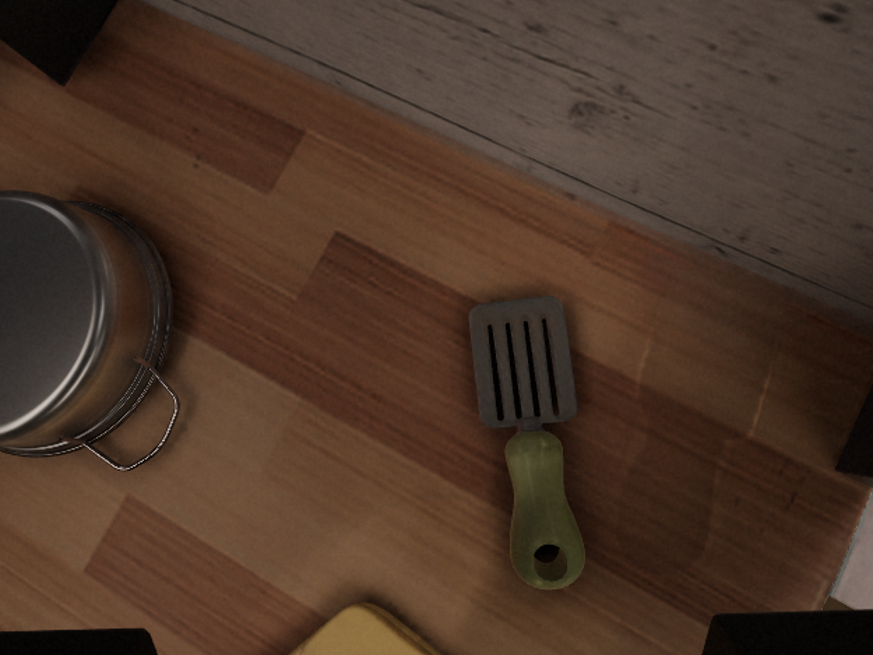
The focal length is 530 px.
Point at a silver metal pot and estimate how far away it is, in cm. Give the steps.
Position in the image: (32, 284)
Endpoints: (44, 194), (44, 458)
Apparent span = 458 - 194 = 264 px
Actual span ≈ 9.3 cm
Distance from the camera = focal length * actual span / apparent span = 530 * 9.3 / 264 = 18.7 cm
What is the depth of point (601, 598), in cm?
17.2
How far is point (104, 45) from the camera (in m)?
0.22
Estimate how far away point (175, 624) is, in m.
0.18
